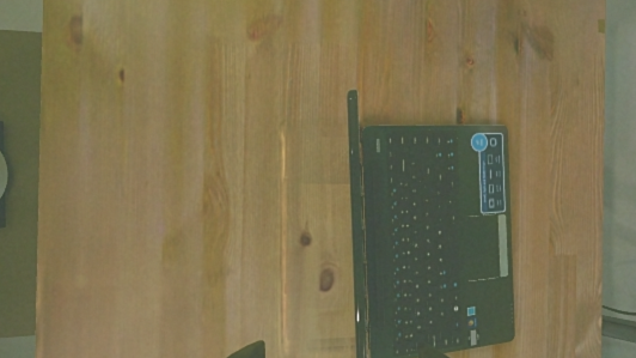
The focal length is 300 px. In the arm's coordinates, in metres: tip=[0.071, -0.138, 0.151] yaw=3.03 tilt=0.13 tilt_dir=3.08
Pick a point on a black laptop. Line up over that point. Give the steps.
Black laptop: pixel (417, 290)
Where the gripper would land: (326, 245)
Error right in the picture: about 0.114 m
Error up in the picture: about -0.055 m
Picture right, in the arm's axes = (cos(yaw), sin(yaw)) = (cos(3.03), sin(3.03)) = (-0.994, 0.111)
Picture up, in the arm's axes = (-sin(yaw), cos(yaw)) = (-0.111, -0.994)
Move = error right * picture right + error up * picture up = 0.114 * (-0.994, 0.111) + (-0.055) * (-0.111, -0.994) = (-0.107, 0.067) m
New position = tip + move = (0.071, -0.138) + (-0.107, 0.067) = (-0.036, -0.071) m
Distance to move = sqrt((-0.107)^2 + 0.067^2) = 0.126 m
Lined up before moving (within 0.02 m)? 0.126 >= 0.02, so no
